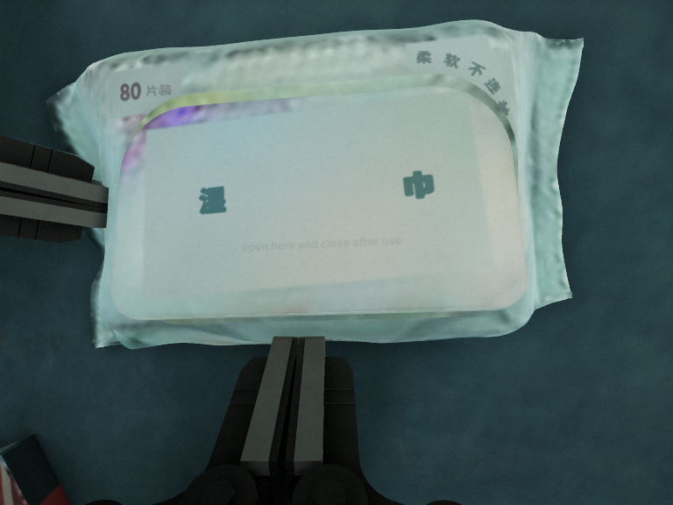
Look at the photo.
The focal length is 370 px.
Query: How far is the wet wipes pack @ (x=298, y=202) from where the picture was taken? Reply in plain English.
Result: 100 mm or so.
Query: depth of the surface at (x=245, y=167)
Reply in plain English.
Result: 103 mm, roughly.
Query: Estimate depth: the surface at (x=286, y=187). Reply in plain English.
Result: 101 mm from the camera.
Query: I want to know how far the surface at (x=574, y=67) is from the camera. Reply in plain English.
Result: Somewhere near 139 mm.
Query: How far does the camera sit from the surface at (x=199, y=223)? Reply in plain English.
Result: 101 mm.
